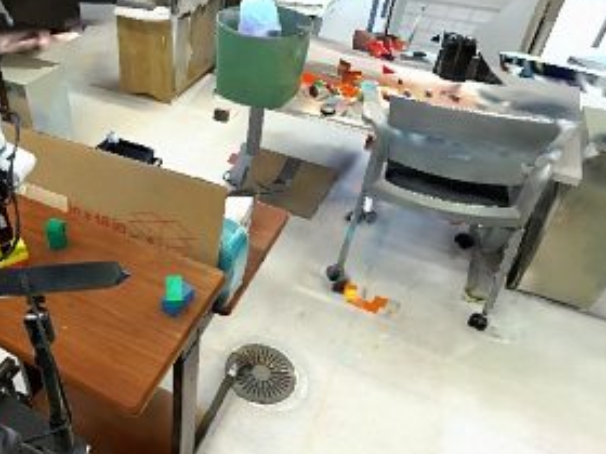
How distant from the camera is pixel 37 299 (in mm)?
461

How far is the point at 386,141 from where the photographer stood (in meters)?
1.83

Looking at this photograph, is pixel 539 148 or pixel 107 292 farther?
pixel 539 148

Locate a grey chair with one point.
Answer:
(453, 158)

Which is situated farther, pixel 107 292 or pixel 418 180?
pixel 418 180

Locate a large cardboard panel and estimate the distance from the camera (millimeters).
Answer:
(83, 174), 1038 millimeters

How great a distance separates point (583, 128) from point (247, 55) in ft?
3.72

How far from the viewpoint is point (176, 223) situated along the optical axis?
3.348 ft

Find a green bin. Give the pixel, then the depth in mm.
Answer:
(256,70), 1824 mm

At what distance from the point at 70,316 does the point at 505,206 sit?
147.2cm

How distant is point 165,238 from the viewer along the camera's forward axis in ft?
3.42

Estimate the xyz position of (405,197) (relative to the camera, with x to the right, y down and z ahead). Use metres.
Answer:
(0.302, -0.101, 1.872)

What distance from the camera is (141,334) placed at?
857 millimetres

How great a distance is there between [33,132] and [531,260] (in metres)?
1.79

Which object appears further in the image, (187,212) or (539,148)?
(539,148)

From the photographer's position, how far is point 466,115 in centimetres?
165.3

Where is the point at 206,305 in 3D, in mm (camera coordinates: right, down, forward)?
(-182, 144, 943)

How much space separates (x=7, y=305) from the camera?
839 millimetres

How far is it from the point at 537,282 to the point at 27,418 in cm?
195.2

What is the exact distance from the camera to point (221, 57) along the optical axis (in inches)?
73.39
